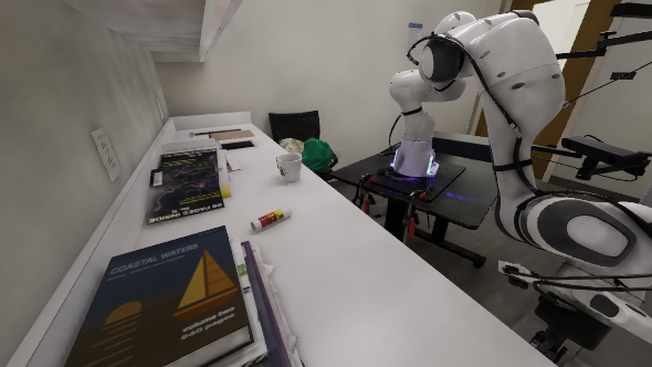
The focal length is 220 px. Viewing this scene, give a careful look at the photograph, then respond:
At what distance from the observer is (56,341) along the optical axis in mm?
257

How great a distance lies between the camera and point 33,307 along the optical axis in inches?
10.10

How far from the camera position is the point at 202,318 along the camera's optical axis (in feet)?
0.93

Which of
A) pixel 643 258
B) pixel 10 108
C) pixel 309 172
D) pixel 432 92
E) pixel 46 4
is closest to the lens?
pixel 10 108

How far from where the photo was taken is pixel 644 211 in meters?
0.36

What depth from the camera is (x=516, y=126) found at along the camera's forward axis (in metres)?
0.40

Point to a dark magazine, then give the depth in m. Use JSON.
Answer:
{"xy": [176, 186], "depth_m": 0.708}

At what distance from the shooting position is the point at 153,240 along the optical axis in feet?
1.77

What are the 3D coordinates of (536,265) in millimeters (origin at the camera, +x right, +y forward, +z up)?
(1457, 1640, -570)

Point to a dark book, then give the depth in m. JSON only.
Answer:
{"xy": [123, 326], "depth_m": 0.274}

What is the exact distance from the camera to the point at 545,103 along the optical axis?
372mm

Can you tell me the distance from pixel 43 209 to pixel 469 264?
2.01 meters

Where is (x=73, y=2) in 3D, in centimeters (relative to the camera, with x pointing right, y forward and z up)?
(-57.8, 46.9, 41.3)

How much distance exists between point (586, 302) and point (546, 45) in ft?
1.32

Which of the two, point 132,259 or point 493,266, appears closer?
point 132,259

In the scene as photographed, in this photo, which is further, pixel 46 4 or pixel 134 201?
pixel 134 201

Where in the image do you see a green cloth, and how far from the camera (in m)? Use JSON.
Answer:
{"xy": [313, 159], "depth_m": 1.700}

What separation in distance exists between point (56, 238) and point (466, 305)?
662 millimetres

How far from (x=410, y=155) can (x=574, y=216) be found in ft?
1.85

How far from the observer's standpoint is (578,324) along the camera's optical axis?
369 millimetres
